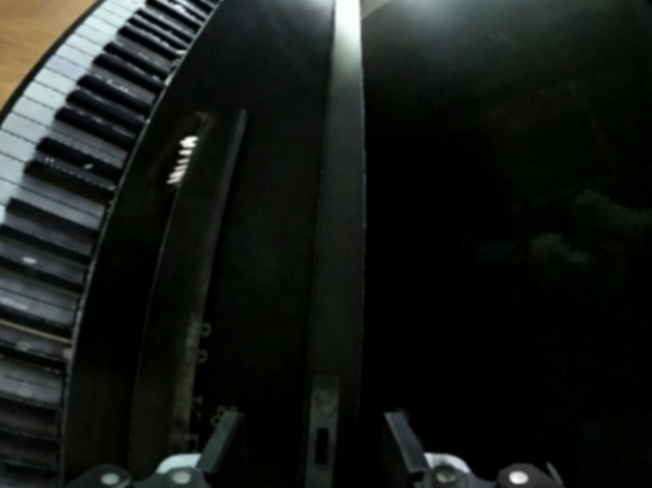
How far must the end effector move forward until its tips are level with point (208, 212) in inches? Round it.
About 4 inches along the axis.

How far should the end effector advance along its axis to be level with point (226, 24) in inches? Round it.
Point (226, 24): 9 inches.

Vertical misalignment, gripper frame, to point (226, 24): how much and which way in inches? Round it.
Approximately 14 inches up.

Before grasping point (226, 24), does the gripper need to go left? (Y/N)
Y.

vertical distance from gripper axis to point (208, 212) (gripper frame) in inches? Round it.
Around 4 inches up, I think.

